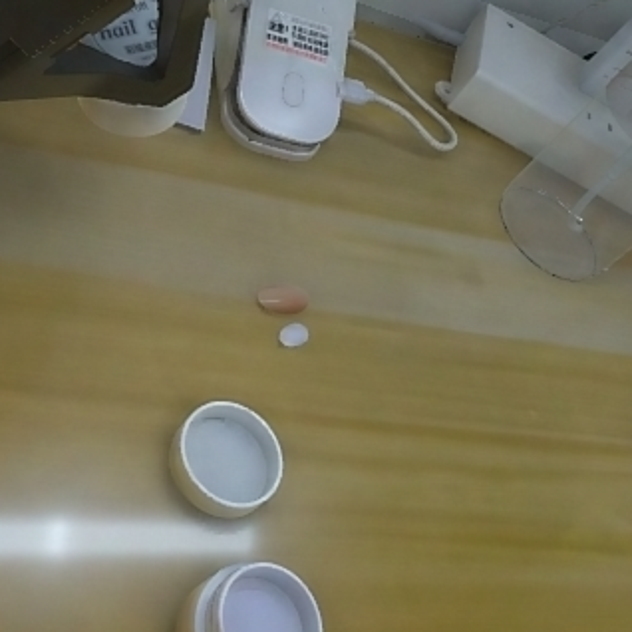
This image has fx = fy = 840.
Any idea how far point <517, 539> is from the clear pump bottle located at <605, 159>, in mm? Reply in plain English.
Approximately 156 millimeters.
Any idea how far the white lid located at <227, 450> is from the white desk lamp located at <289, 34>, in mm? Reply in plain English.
Approximately 177 millimeters.
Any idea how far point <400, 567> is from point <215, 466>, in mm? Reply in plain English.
Approximately 67 millimeters.
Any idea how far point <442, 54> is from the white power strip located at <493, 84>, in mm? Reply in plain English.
Approximately 59 millimeters.
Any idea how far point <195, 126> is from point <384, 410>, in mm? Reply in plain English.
Approximately 132 millimeters.
